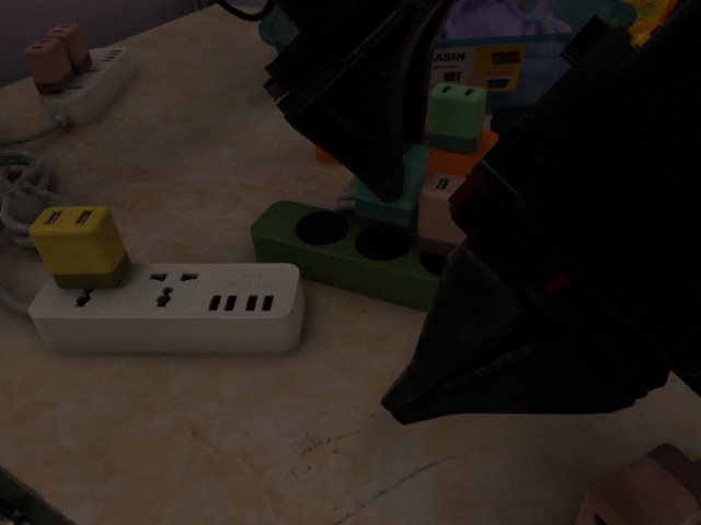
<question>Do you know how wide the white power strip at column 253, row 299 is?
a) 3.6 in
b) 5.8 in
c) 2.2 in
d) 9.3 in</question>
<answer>c</answer>
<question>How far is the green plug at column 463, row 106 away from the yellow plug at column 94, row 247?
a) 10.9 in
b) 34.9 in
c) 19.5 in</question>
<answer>a</answer>
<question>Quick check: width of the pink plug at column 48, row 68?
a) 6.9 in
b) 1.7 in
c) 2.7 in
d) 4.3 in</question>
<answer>b</answer>
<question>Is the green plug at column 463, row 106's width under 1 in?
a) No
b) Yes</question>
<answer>a</answer>
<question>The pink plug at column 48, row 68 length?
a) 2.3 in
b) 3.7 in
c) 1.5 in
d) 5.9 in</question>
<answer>a</answer>
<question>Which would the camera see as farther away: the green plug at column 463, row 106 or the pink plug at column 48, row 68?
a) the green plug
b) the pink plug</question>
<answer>b</answer>
